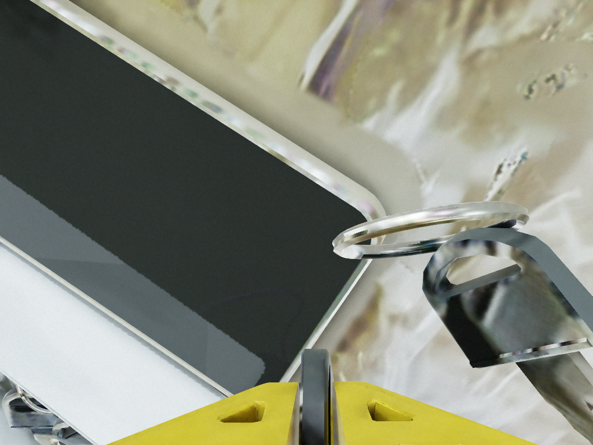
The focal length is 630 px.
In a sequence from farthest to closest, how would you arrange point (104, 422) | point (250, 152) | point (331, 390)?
point (104, 422) > point (250, 152) > point (331, 390)

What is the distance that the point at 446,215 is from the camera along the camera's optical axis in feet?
0.230

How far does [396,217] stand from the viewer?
71 mm

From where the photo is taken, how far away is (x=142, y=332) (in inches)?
8.33

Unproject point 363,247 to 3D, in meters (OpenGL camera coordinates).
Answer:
(0.010, -0.004, -0.090)

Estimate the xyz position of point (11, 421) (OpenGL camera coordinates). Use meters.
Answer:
(-0.107, -0.075, -0.237)

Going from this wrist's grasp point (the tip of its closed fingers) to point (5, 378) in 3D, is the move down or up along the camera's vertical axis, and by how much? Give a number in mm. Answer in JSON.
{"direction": "down", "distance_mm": 38}

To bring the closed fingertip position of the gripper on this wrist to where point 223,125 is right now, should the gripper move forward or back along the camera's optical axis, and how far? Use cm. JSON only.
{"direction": "forward", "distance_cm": 7.5}

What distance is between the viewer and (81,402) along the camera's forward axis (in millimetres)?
195

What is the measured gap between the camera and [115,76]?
174 mm

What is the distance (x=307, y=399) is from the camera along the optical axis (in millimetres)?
82

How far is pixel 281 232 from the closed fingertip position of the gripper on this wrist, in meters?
0.086

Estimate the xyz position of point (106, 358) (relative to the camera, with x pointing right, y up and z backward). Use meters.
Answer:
(-0.063, -0.045, -0.211)

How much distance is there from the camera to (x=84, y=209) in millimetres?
198

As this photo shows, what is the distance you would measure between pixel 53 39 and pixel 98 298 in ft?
0.278

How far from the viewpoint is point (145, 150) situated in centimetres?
18.0

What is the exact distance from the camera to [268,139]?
0.167m

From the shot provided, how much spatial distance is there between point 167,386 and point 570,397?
15.5cm

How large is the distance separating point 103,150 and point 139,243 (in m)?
0.030

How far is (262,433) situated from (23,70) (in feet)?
0.496

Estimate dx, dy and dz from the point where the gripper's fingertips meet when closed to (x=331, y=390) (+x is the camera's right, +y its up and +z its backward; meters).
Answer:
(0.002, 0.003, 0.001)

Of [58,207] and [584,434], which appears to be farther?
[58,207]

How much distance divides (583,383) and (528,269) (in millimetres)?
19

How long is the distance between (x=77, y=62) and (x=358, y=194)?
0.087 metres

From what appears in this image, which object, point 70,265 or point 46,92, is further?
point 70,265

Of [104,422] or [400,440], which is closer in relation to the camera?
[400,440]

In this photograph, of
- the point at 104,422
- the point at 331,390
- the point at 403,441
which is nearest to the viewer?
the point at 403,441
